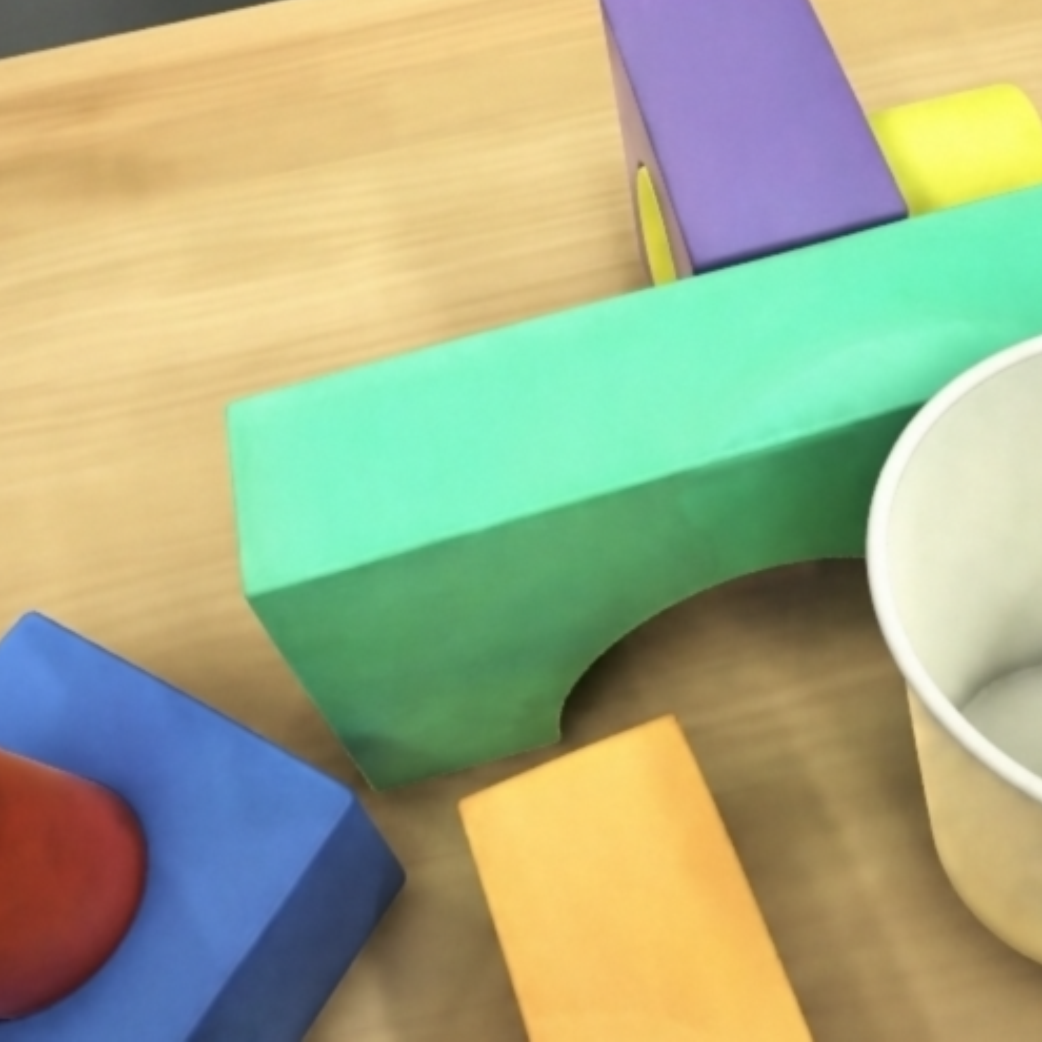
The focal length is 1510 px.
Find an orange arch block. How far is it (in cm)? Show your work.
Location: (632, 815)
Edge pixels: (509, 971), (744, 874)
Apparent size = sqrt((744 - 509)^2 + (971 - 874)^2) = 254 px
True size: about 3.7 cm
Distance from the camera = focal length * true size / apparent size = 1510 * 3.7 / 254 = 22.0 cm
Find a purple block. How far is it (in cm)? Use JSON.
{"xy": [744, 68], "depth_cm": 27.1}
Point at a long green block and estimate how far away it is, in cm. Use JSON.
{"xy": [373, 542], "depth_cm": 22.2}
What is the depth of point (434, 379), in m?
0.238
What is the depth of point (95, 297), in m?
0.363
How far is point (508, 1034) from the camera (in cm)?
25.3
